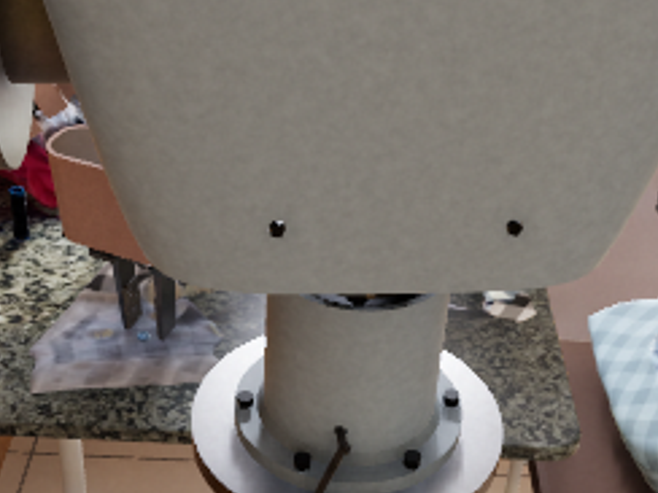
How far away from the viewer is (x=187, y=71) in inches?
18.08

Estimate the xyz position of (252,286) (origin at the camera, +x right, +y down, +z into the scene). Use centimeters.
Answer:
(-3.4, 1.9, 51.9)

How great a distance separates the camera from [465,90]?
47.2cm

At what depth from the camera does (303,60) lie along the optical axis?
0.46 meters

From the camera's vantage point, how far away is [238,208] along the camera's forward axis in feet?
1.62

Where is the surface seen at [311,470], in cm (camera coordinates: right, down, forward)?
(-1.0, 12.3, 63.1)

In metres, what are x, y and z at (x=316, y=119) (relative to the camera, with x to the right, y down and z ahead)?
(-0.005, -0.051, 0.473)

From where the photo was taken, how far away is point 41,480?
6.604 ft

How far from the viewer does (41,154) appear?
131.2 cm

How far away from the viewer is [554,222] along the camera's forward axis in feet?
1.69

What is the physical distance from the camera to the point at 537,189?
0.50m

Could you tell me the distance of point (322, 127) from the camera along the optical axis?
0.47m
